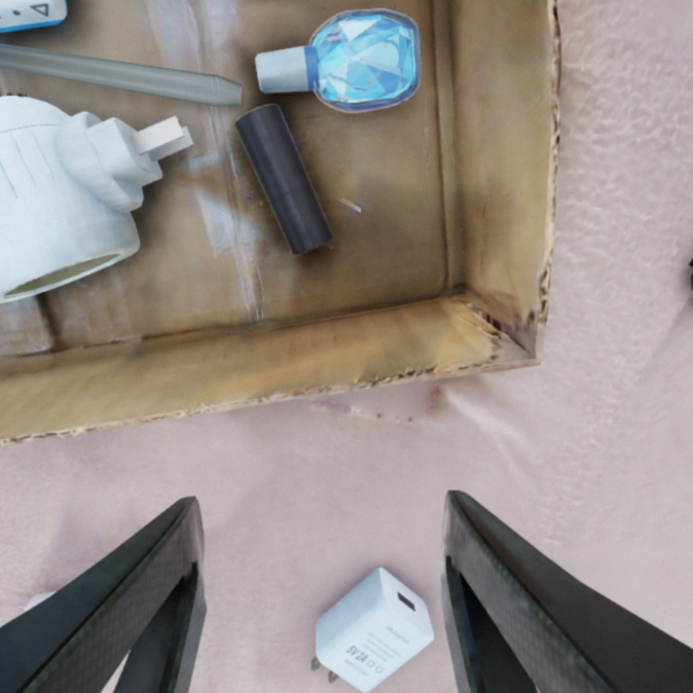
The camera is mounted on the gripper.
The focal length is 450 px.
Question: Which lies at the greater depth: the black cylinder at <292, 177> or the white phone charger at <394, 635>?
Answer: the white phone charger

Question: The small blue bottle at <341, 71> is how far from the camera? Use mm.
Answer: about 155 millimetres

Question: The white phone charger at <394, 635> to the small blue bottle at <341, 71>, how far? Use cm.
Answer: about 24.4 centimetres

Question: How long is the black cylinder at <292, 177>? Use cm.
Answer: about 5.1 centimetres

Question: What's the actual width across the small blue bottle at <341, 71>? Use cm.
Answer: about 4.0 centimetres

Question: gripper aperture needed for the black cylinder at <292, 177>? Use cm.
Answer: about 1.7 centimetres

